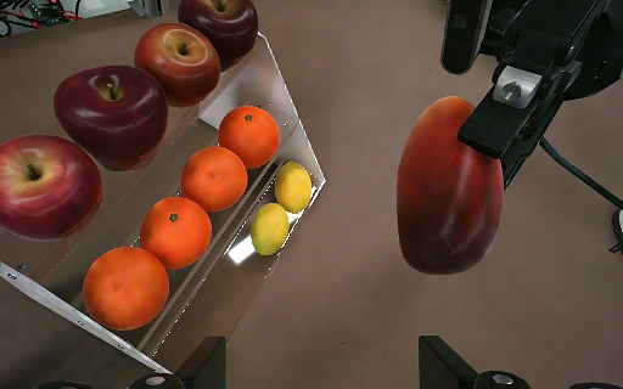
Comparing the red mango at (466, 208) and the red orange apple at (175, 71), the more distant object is the red orange apple.
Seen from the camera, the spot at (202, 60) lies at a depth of 36 centimeters.
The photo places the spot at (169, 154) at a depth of 59 centimeters.
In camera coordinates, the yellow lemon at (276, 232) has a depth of 53 centimeters.
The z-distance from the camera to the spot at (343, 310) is 57 centimeters.
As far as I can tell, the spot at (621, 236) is 81 centimeters from the camera.
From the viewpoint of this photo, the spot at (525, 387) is 9 centimeters away.
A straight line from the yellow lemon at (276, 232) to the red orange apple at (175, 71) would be 26 centimeters long.
